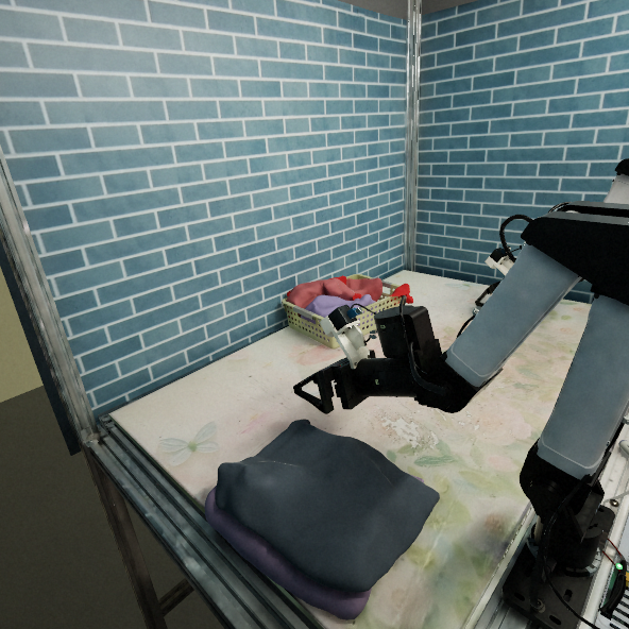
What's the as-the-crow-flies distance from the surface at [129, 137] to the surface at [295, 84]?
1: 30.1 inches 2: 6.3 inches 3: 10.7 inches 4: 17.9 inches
4
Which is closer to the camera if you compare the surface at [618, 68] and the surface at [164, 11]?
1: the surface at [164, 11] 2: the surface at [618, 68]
1
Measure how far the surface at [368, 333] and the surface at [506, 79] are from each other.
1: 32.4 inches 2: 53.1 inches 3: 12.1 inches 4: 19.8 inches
1
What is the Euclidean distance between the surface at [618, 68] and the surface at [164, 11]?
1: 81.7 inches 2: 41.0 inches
2
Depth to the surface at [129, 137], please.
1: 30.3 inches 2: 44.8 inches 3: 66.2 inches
1
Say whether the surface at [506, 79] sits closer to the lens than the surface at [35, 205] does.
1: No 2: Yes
1
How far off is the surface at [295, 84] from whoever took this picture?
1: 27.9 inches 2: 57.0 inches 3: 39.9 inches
3
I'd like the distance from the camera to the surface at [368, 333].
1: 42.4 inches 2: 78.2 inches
1
